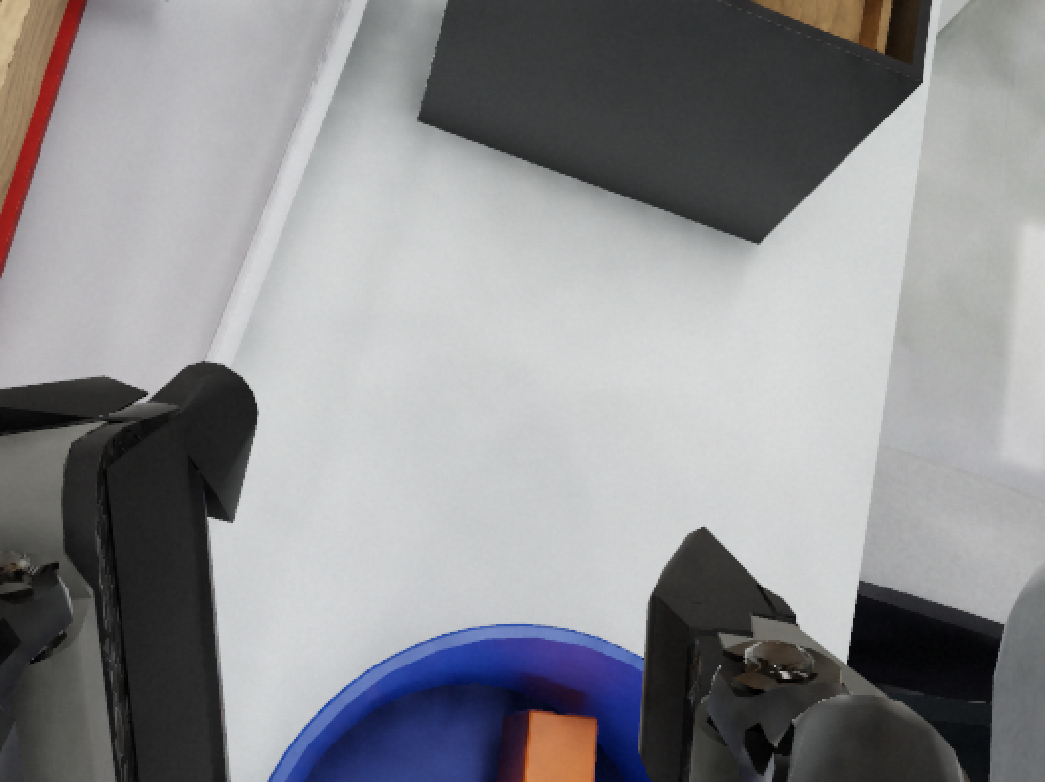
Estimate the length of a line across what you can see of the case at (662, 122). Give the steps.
Real span ≈ 14.4 cm
Edge pixels: (423, 122), (881, 122)
Span in the image = 881 − 423 = 458 px
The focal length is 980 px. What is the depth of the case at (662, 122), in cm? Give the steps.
Distance = focal length × real span ÷ span in the image = 980 × 14.4 ÷ 458 = 30.8 cm
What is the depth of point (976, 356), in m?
1.319
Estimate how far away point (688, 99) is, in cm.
29.3
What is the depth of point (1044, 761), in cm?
31.6
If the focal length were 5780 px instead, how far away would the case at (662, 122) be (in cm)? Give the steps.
Distance = focal length × real span ÷ span in the image = 5780 × 14.4 ÷ 458 = 181.7 cm
